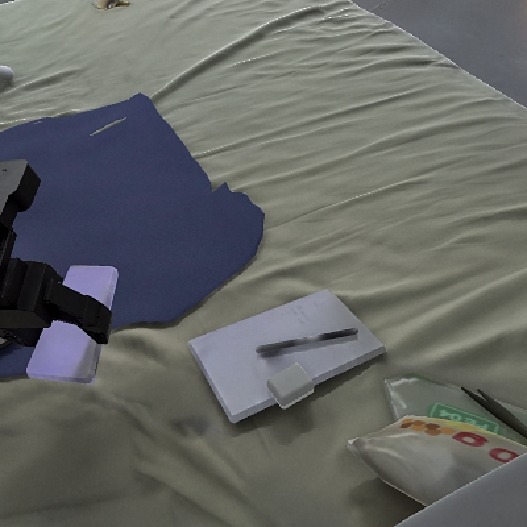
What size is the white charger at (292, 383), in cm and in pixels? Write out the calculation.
Physical span ≈ 5.0 cm
Endpoints: (272, 396), (308, 374)
Apparent span = sqrt((308 - 272)^2 + (396 - 374)^2) = 42 px
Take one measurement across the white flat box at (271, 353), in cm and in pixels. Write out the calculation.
Physical span ≈ 21.6 cm
Endpoints: (208, 383), (354, 315)
Apparent span = sqrt((354 - 208)^2 + (383 - 315)^2) = 161 px
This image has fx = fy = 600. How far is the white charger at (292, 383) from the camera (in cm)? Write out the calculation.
Distance = focal length * physical span / apparent span = 600 * 5.0 / 42 = 71.4 cm
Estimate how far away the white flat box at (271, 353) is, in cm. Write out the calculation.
Distance = focal length * physical span / apparent span = 600 * 21.6 / 161 = 80.5 cm
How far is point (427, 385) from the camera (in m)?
0.740
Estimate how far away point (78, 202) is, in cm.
106.1
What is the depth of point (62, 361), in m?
0.677
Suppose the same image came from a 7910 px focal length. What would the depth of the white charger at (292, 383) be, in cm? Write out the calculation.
Distance = focal length * physical span / apparent span = 7910 * 5.0 / 42 = 941.7 cm
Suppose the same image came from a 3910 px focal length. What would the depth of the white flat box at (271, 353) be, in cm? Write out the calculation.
Distance = focal length * physical span / apparent span = 3910 * 21.6 / 161 = 524.6 cm
